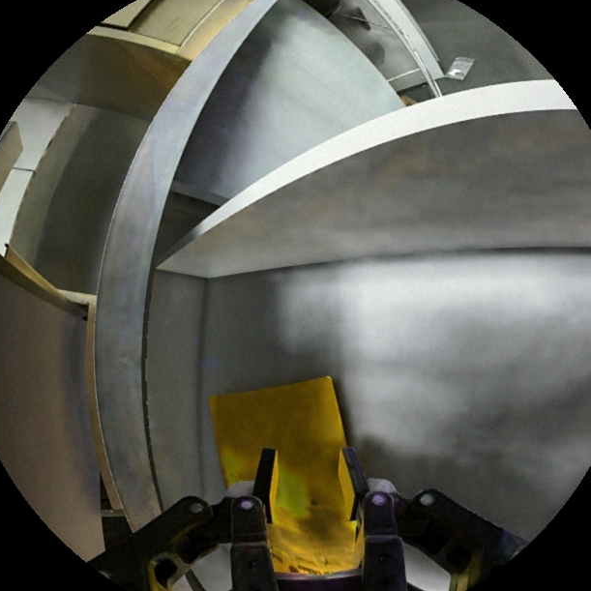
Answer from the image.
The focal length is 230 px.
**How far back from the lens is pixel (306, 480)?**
Its depth is about 130mm.

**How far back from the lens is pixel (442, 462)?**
Its depth is about 84mm.

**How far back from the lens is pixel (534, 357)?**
Its depth is about 63mm.

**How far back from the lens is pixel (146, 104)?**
Its depth is about 394mm.

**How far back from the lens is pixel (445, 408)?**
Its depth is about 92mm.

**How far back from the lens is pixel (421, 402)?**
Its depth is about 103mm.

